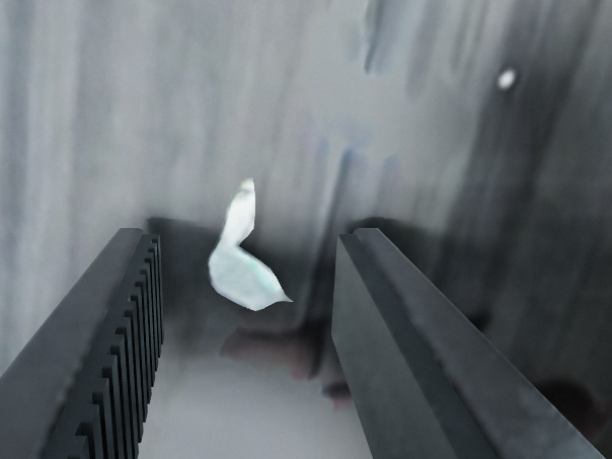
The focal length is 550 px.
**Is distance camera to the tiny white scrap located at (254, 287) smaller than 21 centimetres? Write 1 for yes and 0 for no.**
1

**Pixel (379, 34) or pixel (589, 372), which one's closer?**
Pixel (379, 34)

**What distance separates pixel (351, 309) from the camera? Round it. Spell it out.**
Nine centimetres

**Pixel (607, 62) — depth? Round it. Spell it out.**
Ten centimetres

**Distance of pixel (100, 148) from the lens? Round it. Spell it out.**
Ten centimetres

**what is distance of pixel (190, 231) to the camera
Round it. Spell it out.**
Ten centimetres

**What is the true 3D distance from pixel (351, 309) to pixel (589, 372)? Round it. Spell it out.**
Seven centimetres

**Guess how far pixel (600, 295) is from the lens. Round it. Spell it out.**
Twelve centimetres

